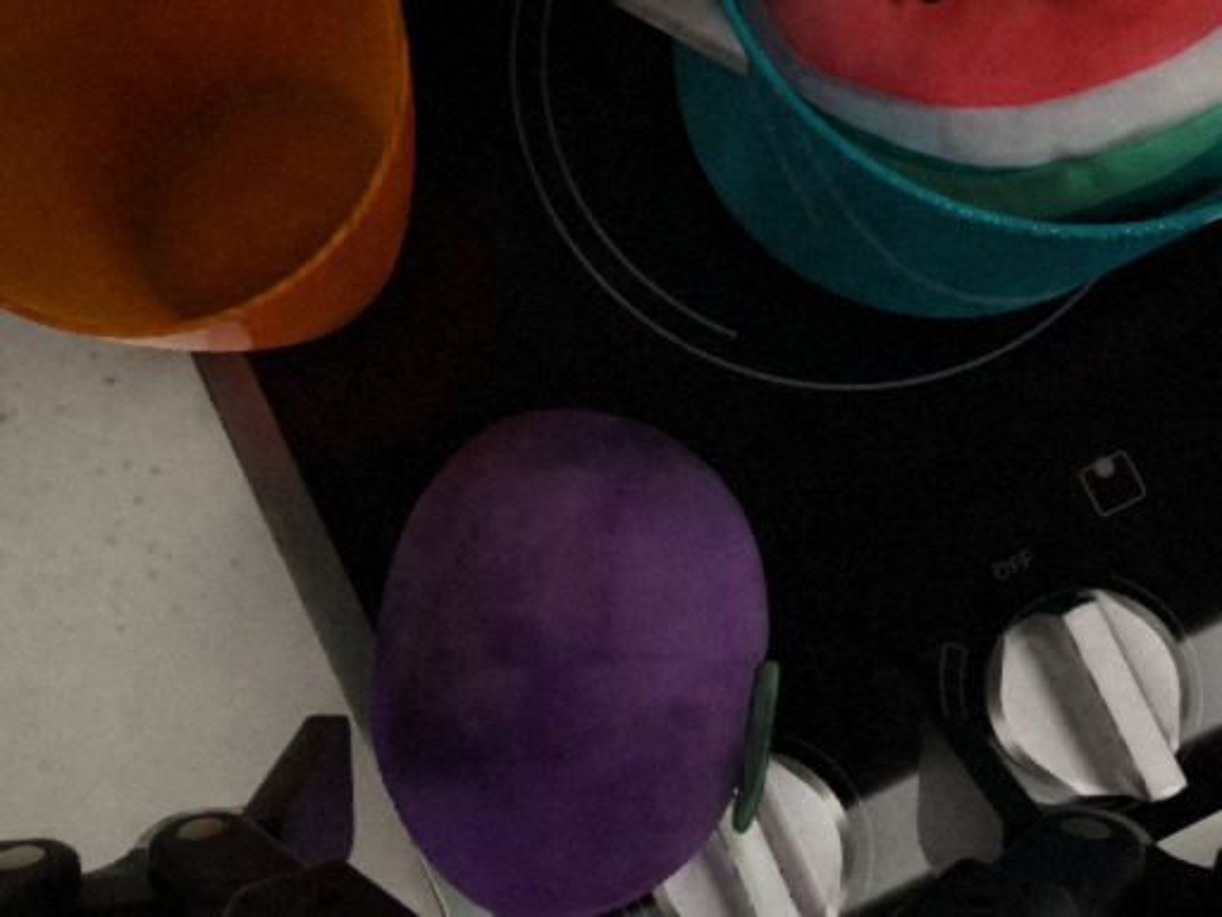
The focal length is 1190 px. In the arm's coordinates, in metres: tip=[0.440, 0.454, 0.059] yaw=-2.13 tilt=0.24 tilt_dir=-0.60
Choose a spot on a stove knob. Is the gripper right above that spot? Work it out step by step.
Stove knob: at (1127, 691)
Going straight down, the gripper lands at: (629, 710)
Error right in the picture ≈ 0.092 m
Error up in the picture ≈ 0.006 m
Picture right, in the arm's axes = (cos(yaw), sin(yaw)) = (cos(-2.13), sin(-2.13)) = (-0.531, -0.848)
Picture up, in the arm's axes = (-sin(yaw), cos(yaw)) = (0.848, -0.531)
Move = error right × picture right + error up × picture up = 0.092 × (-0.531, -0.848) + 0.006 × (0.848, -0.531) = (-0.044, -0.081) m
New position = tip + move = (0.440, 0.454) + (-0.044, -0.081) = (0.396, 0.373) m
Distance to move = √((-0.044)² + (-0.081)²) = 0.092 m
Lined up (within 0.02 m)? 0.092 ≥ 0.02, so no
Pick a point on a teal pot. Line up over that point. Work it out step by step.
Teal pot: at (834, 242)
Going straight down, the gripper lands at: (629, 710)
Error right in the picture ≈ 0.034 m
Error up in the picture ≈ 0.085 m
Picture right, in the arm's axes = (cos(yaw), sin(yaw)) = (cos(-2.13), sin(-2.13)) = (-0.531, -0.848)
Picture up, in the arm's axes = (-sin(yaw), cos(yaw)) = (0.848, -0.531)
Move = error right × picture right + error up × picture up = 0.034 × (-0.531, -0.848) + 0.085 × (0.848, -0.531) = (0.054, -0.074) m
New position = tip + move = (0.440, 0.454) + (0.054, -0.074) = (0.494, 0.380) m
Distance to move = √(0.054² + (-0.074)²) = 0.092 m
Already lined up (within 0.02 m)? 0.092 ≥ 0.02, so no
